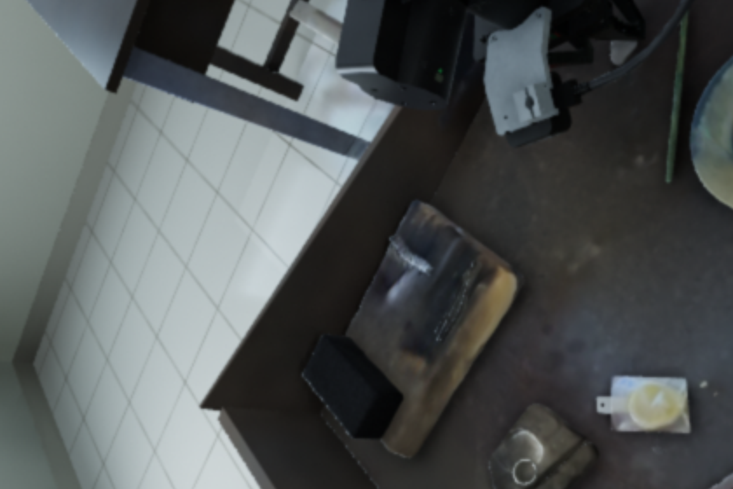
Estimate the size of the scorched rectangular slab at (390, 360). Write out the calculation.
Actual span ≈ 20.1 cm
Endpoints: (346, 431), (471, 235)
Span in pixels = sqrt((471 - 346)^2 + (431 - 235)^2) = 232 px
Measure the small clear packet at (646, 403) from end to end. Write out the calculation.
Actual span ≈ 6.8 cm
Endpoints: (597, 402), (687, 405)
Span in pixels = sqrt((687 - 597)^2 + (405 - 402)^2) = 90 px
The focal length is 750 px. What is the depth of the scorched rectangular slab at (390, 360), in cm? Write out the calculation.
Distance = focal length * actual span / span in pixels = 750 * 20.1 / 232 = 65.0 cm
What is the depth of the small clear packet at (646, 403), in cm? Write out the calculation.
Distance = focal length * actual span / span in pixels = 750 * 6.8 / 90 = 56.7 cm
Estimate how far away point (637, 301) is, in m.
0.550
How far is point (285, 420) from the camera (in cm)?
74.8
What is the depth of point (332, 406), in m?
0.673
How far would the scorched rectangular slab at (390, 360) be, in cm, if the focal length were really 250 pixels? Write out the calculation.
Distance = focal length * actual span / span in pixels = 250 * 20.1 / 232 = 21.7 cm
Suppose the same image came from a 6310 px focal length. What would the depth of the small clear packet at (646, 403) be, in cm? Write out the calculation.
Distance = focal length * actual span / span in pixels = 6310 * 6.8 / 90 = 476.8 cm
